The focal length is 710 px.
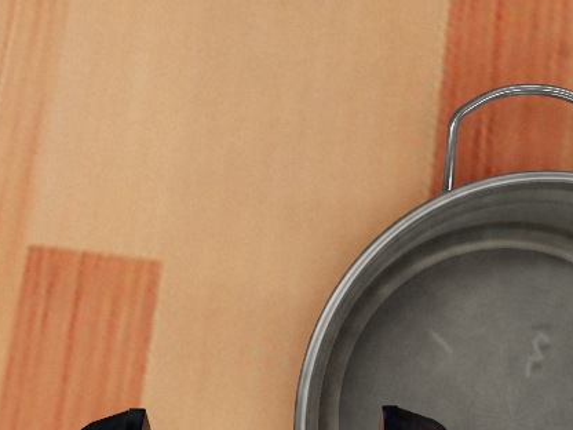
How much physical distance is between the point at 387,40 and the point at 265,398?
0.298ft

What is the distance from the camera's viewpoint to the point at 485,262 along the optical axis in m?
0.16

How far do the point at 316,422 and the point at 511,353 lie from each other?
0.05m

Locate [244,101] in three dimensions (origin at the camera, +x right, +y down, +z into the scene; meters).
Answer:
(-0.010, -0.027, 0.174)

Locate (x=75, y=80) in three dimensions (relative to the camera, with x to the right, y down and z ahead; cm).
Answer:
(-5.0, -3.2, 17.4)

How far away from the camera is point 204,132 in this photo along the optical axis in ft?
0.56

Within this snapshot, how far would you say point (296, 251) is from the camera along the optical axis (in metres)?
0.17

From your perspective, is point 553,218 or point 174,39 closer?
point 553,218

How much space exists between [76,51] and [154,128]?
0.089 feet

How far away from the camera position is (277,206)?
0.17 m

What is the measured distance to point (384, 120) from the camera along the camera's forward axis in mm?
173

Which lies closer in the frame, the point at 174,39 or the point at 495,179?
the point at 495,179

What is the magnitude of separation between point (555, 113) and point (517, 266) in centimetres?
4.0

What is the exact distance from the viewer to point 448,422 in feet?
0.51

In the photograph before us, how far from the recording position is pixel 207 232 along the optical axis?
167 mm

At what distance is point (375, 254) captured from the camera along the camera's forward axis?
13.4cm

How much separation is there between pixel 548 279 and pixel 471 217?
1.16 inches

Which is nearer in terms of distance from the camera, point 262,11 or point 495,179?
point 495,179

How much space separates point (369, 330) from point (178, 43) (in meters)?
0.08

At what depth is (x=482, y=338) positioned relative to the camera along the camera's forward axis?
0.525 ft

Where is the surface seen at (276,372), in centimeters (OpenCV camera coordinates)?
(-0.2, 3.6, 16.0)
